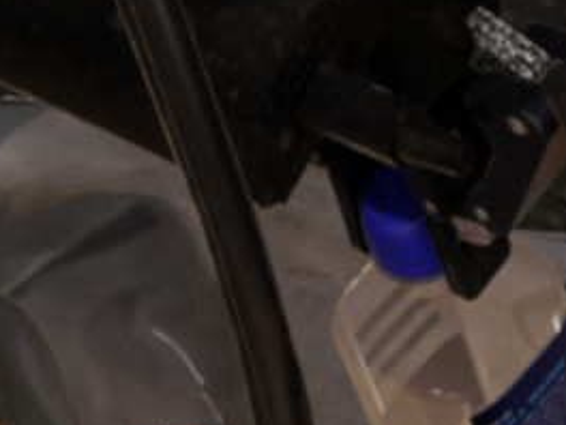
Does the camera see pixel <438, 187> at a greater distance than pixel <281, 69>?
yes
From the camera's viewpoint, is pixel <560, 396> closer in than pixel <31, 65>?
no
Can you tell if pixel <447, 254> is closer to the camera than pixel <316, 56>?
no
How much distance separates the camera from pixel <129, 54>?
32.2 cm
